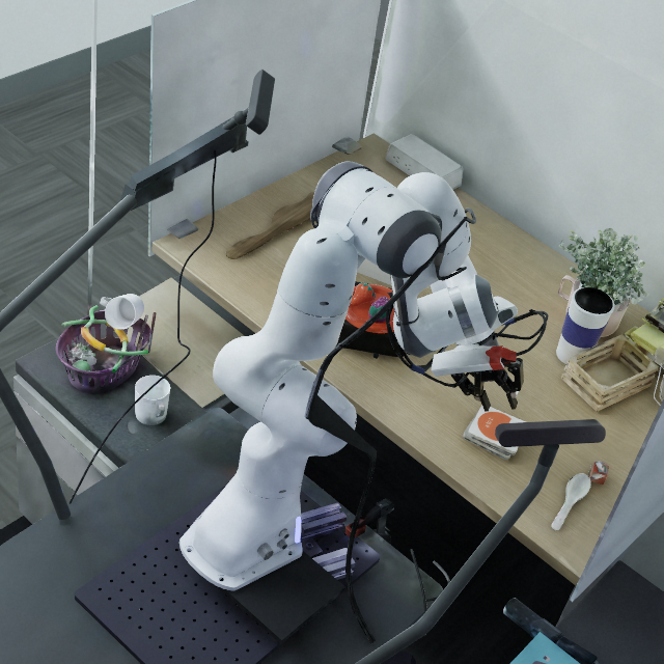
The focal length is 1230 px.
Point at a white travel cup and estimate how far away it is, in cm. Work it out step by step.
Position in the image: (571, 340)
Edges: (563, 323), (600, 335)
Apparent size = √((600 − 563)² + (335 − 323)²) = 39 px
True size ≈ 7.9 cm
Distance = focal length × true size ÷ apparent size = 1230 × 7.9 ÷ 39 = 249.2 cm
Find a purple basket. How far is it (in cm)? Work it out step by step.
Position in the image: (111, 370)
Edges: (88, 315), (124, 380)
Apparent size = √((124 − 88)² + (380 − 315)²) = 74 px
True size ≈ 16.4 cm
Distance = focal length × true size ÷ apparent size = 1230 × 16.4 ÷ 74 = 272.6 cm
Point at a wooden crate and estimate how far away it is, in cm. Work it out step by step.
Position in the image: (610, 380)
Edges: (572, 389), (645, 355)
Apparent size = √((645 − 572)² + (389 − 355)²) = 81 px
True size ≈ 17.5 cm
Distance = focal length × true size ÷ apparent size = 1230 × 17.5 ÷ 81 = 265.7 cm
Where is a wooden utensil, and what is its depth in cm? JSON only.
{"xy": [287, 213], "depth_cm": 283.8}
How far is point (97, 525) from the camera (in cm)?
220.1
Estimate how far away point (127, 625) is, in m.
2.048
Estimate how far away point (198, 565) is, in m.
2.086
